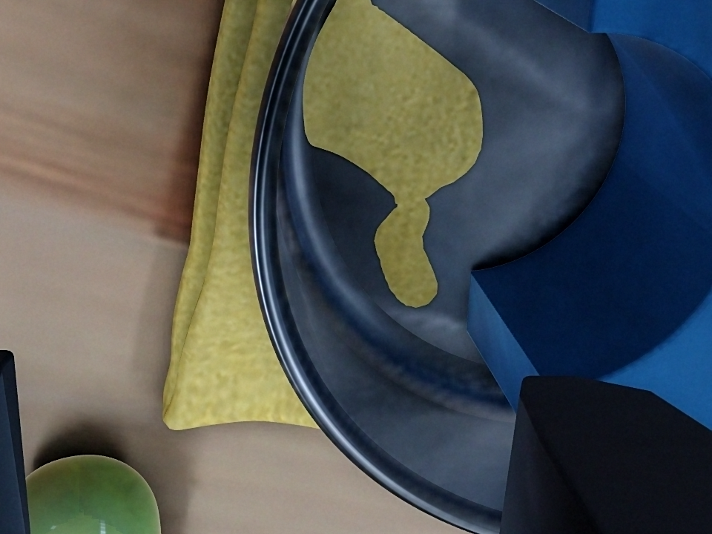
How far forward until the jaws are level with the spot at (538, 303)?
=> 3.8 centimeters
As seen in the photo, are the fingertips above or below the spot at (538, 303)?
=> below
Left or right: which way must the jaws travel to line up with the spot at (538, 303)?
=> right
